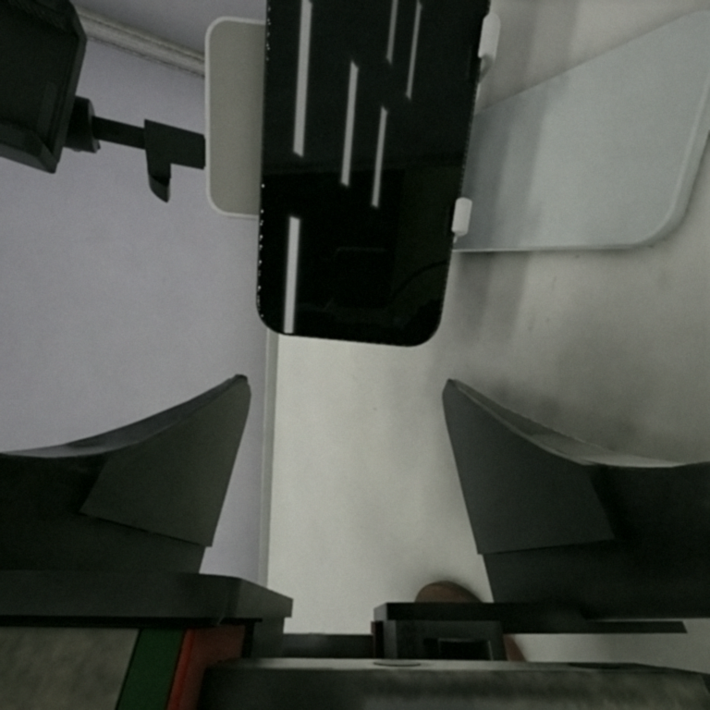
Along the camera's viewing axis, point (650, 308) is 114 mm out.
From the viewpoint of this photo, point (75, 569) is 62 mm away.
Looking at point (615, 206) and point (410, 544), what sits nearer the lens is point (615, 206).
Point (43, 383) sits 420 mm from the camera.
The distance from the camera to point (336, 513) is 346 mm.
Point (131, 44) is at a depth of 363 mm.
The straight-line distance between point (131, 44) and point (43, 383) is 396 mm.
